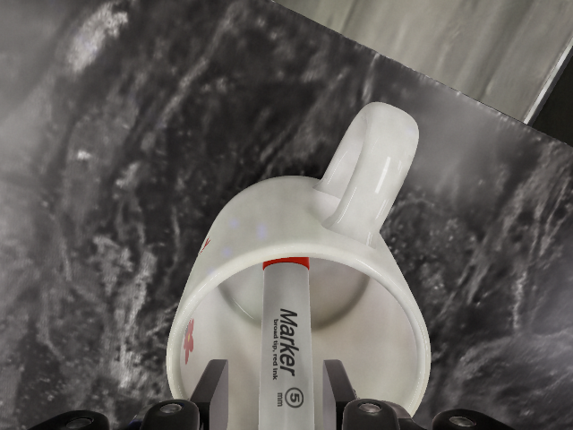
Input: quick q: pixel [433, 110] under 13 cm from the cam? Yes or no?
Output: no
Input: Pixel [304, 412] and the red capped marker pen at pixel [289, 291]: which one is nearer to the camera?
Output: Pixel [304, 412] is closer to the camera.
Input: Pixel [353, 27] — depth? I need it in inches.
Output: It's roughly 43.0 in from the lens.
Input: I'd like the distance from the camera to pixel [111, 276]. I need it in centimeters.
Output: It's 23.3 cm away.
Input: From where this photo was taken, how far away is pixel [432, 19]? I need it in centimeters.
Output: 108.8 cm from the camera.
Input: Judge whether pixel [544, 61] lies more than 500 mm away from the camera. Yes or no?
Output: yes
